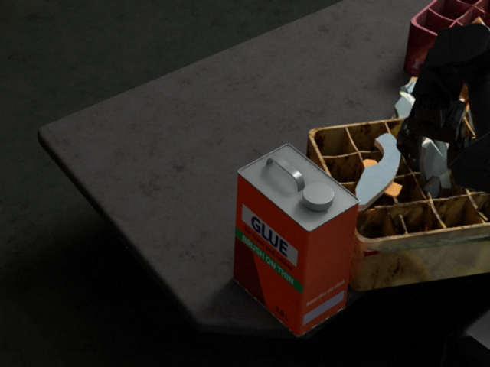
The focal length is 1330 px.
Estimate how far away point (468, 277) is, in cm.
277.1
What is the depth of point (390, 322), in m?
2.675
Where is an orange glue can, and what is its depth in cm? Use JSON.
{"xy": [272, 254], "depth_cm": 212.7}
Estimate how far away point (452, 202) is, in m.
2.274
